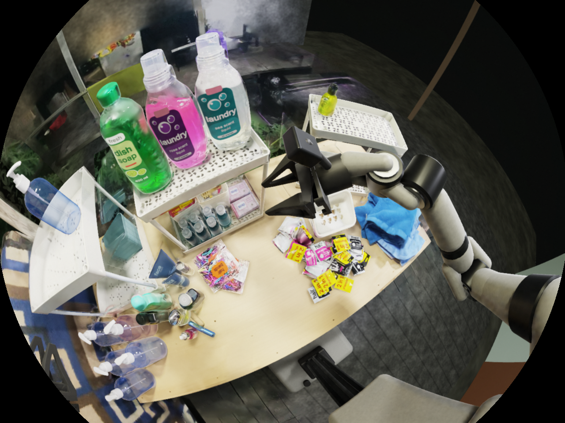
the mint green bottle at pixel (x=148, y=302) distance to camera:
36.3 centimeters
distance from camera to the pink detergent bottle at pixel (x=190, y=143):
32.2 centimeters
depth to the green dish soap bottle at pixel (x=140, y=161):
26.1 centimeters
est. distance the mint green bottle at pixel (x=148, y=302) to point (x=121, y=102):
42.5 centimeters
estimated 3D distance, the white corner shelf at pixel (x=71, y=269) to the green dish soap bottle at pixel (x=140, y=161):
28.3 centimeters
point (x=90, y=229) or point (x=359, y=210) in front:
Point (x=90, y=229)
